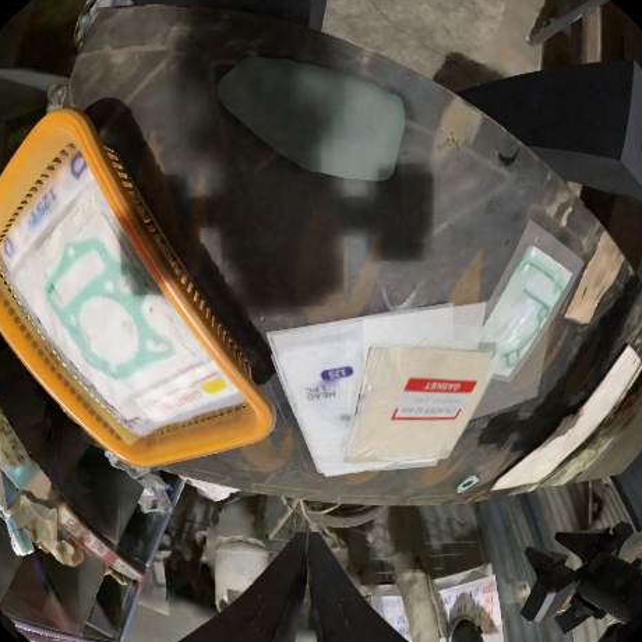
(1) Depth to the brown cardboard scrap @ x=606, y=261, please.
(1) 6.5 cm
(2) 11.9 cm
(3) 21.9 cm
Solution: 3
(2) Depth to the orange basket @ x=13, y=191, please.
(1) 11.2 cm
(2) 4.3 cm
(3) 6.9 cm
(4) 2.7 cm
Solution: 1
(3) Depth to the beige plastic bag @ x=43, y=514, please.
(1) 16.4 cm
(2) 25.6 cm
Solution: 1
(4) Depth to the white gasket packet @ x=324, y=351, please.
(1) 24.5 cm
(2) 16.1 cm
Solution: 1
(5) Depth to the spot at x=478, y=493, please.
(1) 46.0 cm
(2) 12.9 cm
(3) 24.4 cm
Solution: 1
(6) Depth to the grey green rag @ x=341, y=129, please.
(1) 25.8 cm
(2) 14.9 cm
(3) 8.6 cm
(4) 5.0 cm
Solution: 2
